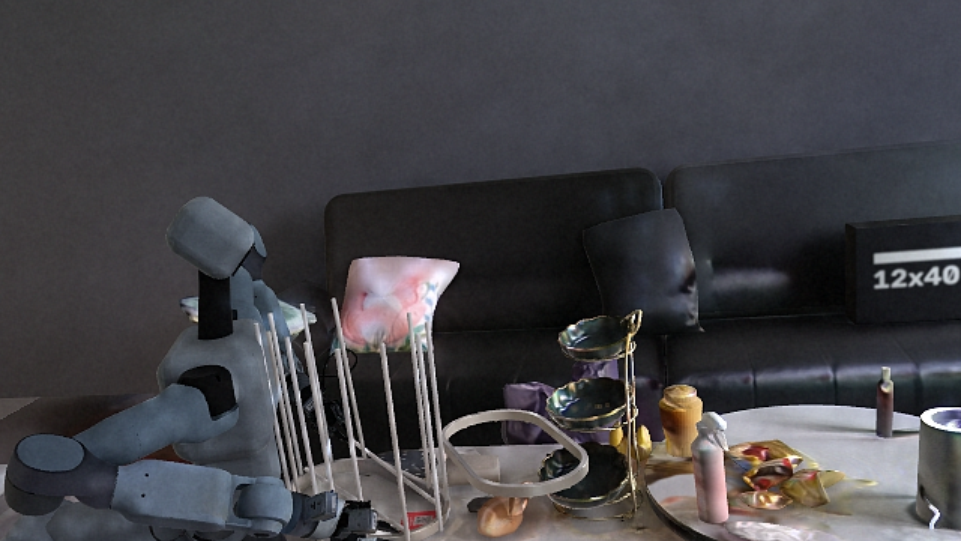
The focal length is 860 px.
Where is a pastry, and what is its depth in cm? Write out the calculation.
Position in the image: (508, 513)
Endpoints: (477, 515), (522, 518)
Apparent size = sqrt((522 - 477)^2 + (518 - 515)^2) = 45 px
Physical size ≈ 8.8 cm
Distance from the camera = focal length * physical size / apparent size = 860 * 8.8 / 45 = 168.2 cm
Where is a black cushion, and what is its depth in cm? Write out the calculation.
Position in the image: (641, 263)
Endpoints: (630, 216), (658, 334)
Apparent size = sqrt((658 - 630)^2 + (334 - 216)^2) = 121 px
Physical size ≈ 43.5 cm
Distance from the camera = focal length * physical size / apparent size = 860 * 43.5 / 121 = 309.2 cm
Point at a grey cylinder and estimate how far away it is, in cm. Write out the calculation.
Position in the image: (948, 441)
Endpoints: (953, 528), (959, 407)
Apparent size = sqrt((959 - 953)^2 + (528 - 407)^2) = 121 px
Physical size ≈ 20.3 cm
Distance from the camera = focal length * physical size / apparent size = 860 * 20.3 / 121 = 144.3 cm
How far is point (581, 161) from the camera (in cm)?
335.3
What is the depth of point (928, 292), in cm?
269.6
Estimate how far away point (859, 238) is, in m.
2.704
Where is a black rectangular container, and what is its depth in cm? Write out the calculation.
Position in the image: (889, 286)
Endpoints: (912, 218), (917, 321)
Apparent size = sqrt((917 - 912)^2 + (321 - 218)^2) = 103 px
Physical size ≈ 32.4 cm
Distance from the camera = focal length * physical size / apparent size = 860 * 32.4 / 103 = 270.5 cm
